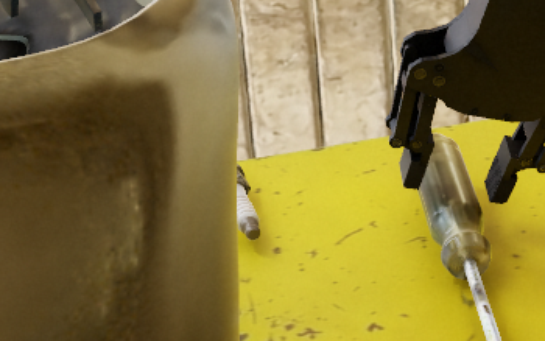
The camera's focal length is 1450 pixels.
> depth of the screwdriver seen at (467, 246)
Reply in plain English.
The distance between the lens and the screwdriver seen at (467, 246) is 67.8 centimetres.
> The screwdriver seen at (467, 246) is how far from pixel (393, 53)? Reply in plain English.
In the real scene, pixel (393, 53) and the screwdriver seen at (467, 246) are separated by 84.5 centimetres, point to point.
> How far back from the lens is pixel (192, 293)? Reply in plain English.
From the viewpoint of this photo, pixel (192, 293) is 40.0 centimetres away.
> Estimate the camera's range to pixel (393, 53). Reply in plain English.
The z-distance from the camera to pixel (393, 53) is 150.7 centimetres.
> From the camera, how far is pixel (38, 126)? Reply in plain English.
In this image, the depth of pixel (38, 126) is roughly 35.6 centimetres.
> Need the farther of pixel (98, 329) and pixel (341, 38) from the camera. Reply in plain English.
Between pixel (98, 329) and pixel (341, 38), the more distant from the lens is pixel (341, 38).
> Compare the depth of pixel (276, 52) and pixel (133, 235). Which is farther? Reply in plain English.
As for pixel (276, 52) and pixel (133, 235), the farther away is pixel (276, 52).
